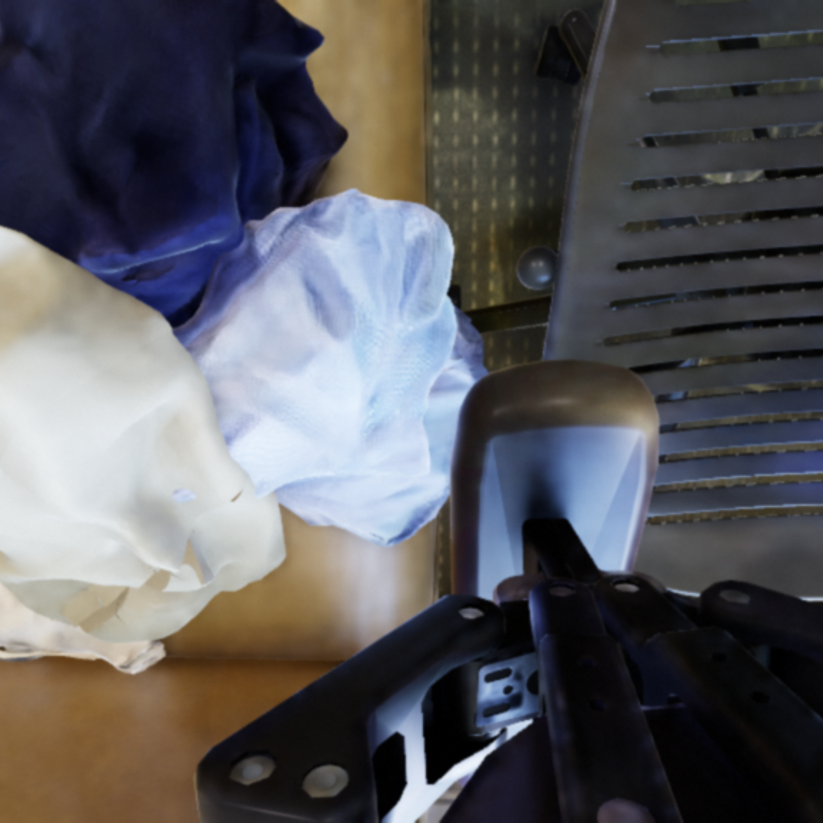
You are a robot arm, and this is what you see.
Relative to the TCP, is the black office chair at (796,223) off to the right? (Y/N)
Y
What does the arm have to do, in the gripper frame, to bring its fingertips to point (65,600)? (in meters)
0.290 m to the left, 0.165 m down, 0.283 m forward
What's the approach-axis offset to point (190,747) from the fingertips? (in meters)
0.279 m
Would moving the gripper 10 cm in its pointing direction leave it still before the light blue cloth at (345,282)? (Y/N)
Y
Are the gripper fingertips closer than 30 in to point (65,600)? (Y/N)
Y
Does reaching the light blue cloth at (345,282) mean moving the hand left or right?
Left
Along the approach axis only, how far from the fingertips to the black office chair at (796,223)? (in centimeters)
30.5 cm
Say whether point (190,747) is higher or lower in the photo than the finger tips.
Lower
